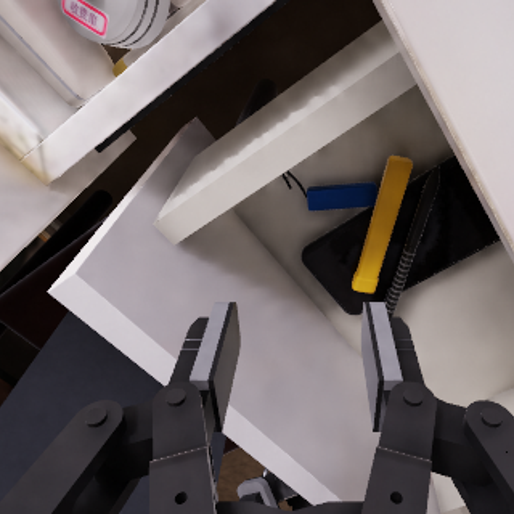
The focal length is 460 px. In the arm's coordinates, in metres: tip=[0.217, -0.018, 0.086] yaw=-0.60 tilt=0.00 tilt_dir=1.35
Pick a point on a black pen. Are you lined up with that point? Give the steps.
Black pen: pixel (434, 185)
Spot straight below the gripper: (307, 150)
Error right in the picture ≈ 0.083 m
Error up in the picture ≈ -0.017 m
Picture right, in the arm's axes = (cos(yaw), sin(yaw)) = (cos(-0.60), sin(-0.60)) = (0.825, -0.565)
Picture up, in the arm's axes = (-sin(yaw), cos(yaw)) = (0.565, 0.825)
Move = error right × picture right + error up × picture up = 0.083 × (0.825, -0.565) + (-0.017) × (0.565, 0.825) = (0.059, -0.061) m
Target = tip + move = (0.217, -0.018) + (0.059, -0.061) = (0.276, -0.079) m
Distance to move = √(0.059² + (-0.061)²) = 0.085 m
Lined up (within 0.02 m)? 0.085 ≥ 0.02, so no
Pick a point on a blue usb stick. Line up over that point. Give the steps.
Blue usb stick: pixel (370, 196)
Spot straight below the gripper: (307, 150)
Error right in the picture ≈ 0.043 m
Error up in the picture ≈ -0.030 m
Picture right, in the arm's axes = (cos(yaw), sin(yaw)) = (cos(-0.60), sin(-0.60)) = (0.825, -0.565)
Picture up, in the arm's axes = (-sin(yaw), cos(yaw)) = (0.565, 0.825)
Move = error right × picture right + error up × picture up = 0.043 × (0.825, -0.565) + (-0.030) × (0.565, 0.825) = (0.019, -0.049) m
Target = tip + move = (0.217, -0.018) + (0.019, -0.049) = (0.236, -0.067) m
Distance to move = √(0.019² + (-0.049)²) = 0.053 m
Lined up already (within 0.02 m)? 0.053 ≥ 0.02, so no
